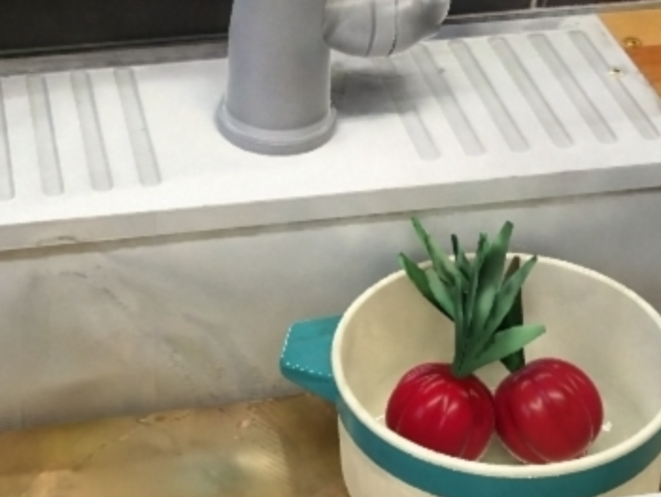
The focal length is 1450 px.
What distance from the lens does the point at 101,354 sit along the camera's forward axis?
1.875 feet

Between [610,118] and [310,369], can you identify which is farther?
[610,118]

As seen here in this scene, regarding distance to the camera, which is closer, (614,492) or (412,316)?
(614,492)

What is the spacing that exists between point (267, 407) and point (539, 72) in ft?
0.598

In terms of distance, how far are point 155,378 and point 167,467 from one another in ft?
0.130

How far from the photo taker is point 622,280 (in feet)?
2.013

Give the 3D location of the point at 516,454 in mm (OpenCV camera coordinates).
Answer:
(69, 77, 547)

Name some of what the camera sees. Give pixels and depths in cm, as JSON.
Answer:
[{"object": "gray faucet lever", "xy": [408, 10], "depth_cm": 54.7}, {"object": "radish", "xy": [465, 429], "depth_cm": 53.3}]

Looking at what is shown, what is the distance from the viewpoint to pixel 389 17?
545mm

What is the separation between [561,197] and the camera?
1.895ft

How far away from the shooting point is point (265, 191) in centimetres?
54.4

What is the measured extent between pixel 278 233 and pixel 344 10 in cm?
8.8

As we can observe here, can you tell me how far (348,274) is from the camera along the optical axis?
57.6cm

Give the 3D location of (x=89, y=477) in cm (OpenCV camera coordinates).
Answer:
(-9.3, 8.8, 55.7)

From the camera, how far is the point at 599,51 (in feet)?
2.099

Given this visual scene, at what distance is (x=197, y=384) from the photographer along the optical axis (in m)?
0.594

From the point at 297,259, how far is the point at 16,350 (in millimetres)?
115
